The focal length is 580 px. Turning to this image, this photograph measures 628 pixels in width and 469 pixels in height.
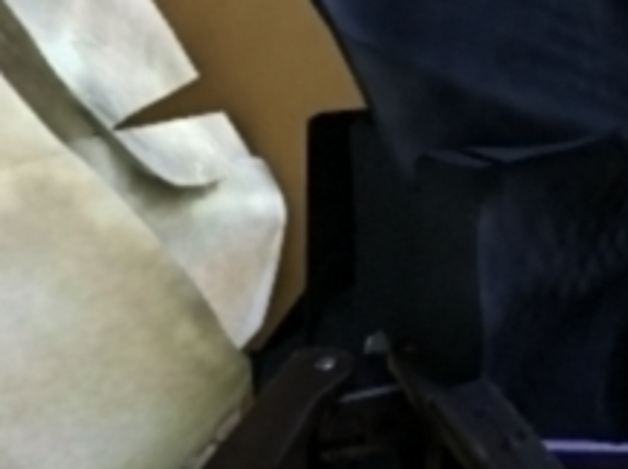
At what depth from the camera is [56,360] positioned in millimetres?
217

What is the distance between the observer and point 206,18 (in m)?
0.350

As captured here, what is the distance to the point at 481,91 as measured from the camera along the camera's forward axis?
10.0cm

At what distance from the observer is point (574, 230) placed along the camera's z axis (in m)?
0.104

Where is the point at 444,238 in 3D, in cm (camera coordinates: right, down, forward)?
(2.5, 0.1, 10.1)

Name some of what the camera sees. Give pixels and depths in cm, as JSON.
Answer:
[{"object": "dark navy cloth", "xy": [531, 238], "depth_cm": 10.0}]

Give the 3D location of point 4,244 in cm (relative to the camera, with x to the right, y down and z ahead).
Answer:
(-8.9, 0.3, 19.5)

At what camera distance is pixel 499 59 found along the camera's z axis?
105 millimetres

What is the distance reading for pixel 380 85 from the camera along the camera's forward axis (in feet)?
0.345

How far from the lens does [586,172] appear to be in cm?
9.6

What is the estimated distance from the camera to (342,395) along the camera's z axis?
11.2 centimetres
